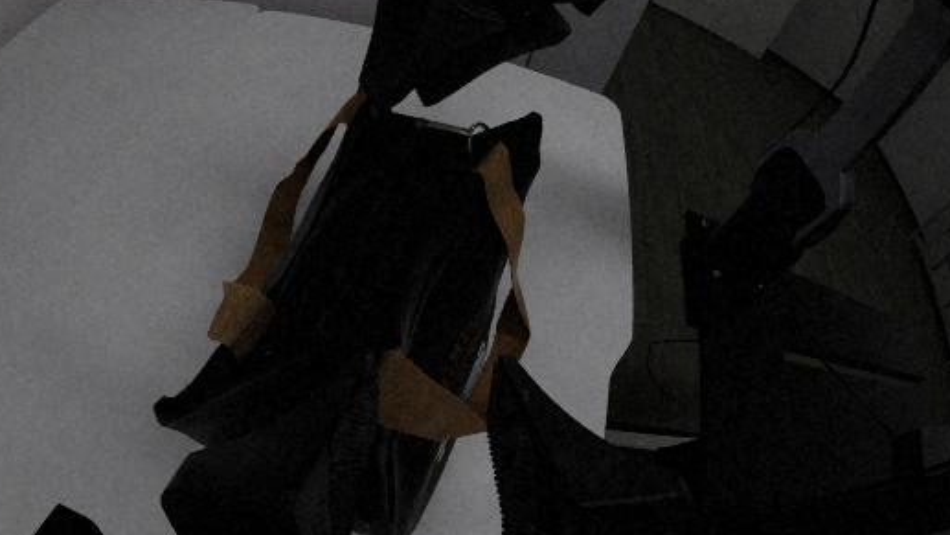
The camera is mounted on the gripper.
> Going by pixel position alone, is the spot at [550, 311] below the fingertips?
No
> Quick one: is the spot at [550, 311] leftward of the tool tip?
No
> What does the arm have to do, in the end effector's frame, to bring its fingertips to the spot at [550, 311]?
Right by 10.3 cm, down by 9.8 cm, forward by 24.5 cm
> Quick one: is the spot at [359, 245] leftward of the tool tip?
Yes
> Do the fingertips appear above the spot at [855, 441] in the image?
Yes
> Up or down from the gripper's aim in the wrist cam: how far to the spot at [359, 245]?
Up by 2.4 cm
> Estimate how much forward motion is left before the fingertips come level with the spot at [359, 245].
Approximately 5.7 cm
